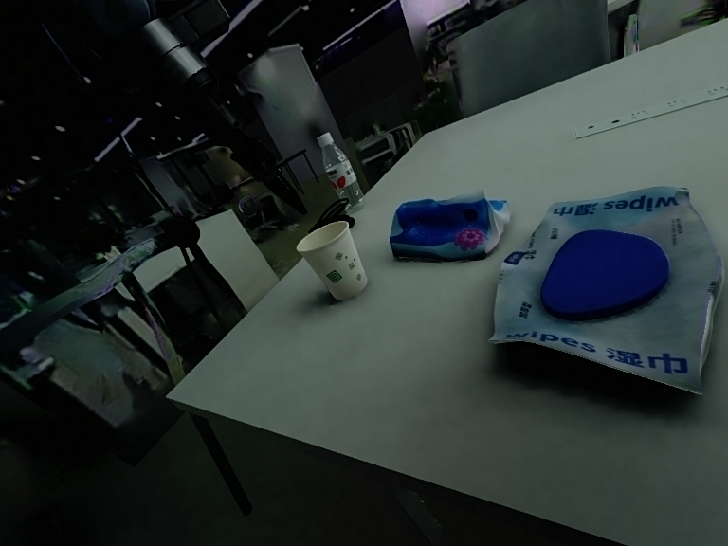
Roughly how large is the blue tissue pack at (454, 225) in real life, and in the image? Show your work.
Real size ≈ 15.6 cm
Opposite edges: (389, 240), (511, 214)
Apparent size = √((511 − 389)² + (240 − 214)²) = 125 px
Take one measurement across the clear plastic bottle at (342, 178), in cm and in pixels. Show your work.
Real size ≈ 15.4 cm
Opposite edges: (326, 145), (358, 209)
Apparent size = √((358 − 326)² + (209 − 145)²) = 72 px
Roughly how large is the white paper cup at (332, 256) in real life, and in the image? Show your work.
Real size ≈ 10.4 cm
Opposite edges: (318, 228), (352, 296)
Apparent size = √((352 − 318)² + (296 − 228)²) = 76 px
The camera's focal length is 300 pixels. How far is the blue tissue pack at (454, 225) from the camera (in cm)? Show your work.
Distance from the camera = focal length × real size / apparent size = 300 × 15.6 / 125 = 37.4 cm
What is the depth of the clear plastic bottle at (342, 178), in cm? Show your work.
Distance from the camera = focal length × real size / apparent size = 300 × 15.4 / 72 = 64.2 cm
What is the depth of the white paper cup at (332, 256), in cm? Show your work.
Distance from the camera = focal length × real size / apparent size = 300 × 10.4 / 76 = 41.1 cm
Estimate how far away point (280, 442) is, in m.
0.273
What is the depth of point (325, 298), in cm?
42.2
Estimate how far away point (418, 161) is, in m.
0.863
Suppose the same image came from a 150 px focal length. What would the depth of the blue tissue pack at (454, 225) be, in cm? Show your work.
Distance from the camera = focal length × real size / apparent size = 150 × 15.6 / 125 = 18.7 cm
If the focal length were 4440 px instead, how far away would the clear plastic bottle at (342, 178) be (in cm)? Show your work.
Distance from the camera = focal length × real size / apparent size = 4440 × 15.4 / 72 = 949.7 cm
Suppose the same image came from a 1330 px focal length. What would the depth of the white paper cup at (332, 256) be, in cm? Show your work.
Distance from the camera = focal length × real size / apparent size = 1330 × 10.4 / 76 = 182.0 cm
